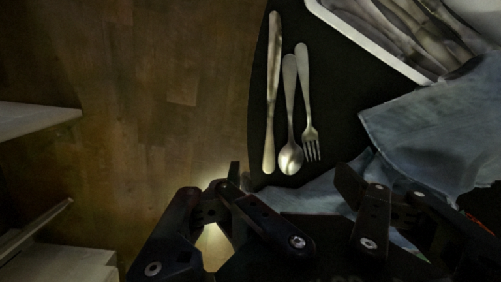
The gripper is lined up with the white cutlery tray at [334, 20] once it moves 2.1 inches right and 5.2 inches up.
To land the fingertips on the silver utensil at [440, 49], translate the gripper 8.1 inches right, 4.3 inches up and 4.4 inches forward.
The surface at [350, 156] is located 7.2 inches from the end effector's fingertips.
Between the spoon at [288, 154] and the surface at [453, 10], the end effector is closest to the spoon.
The surface at [276, 109] lies roughly 4.8 inches from the fingertips.
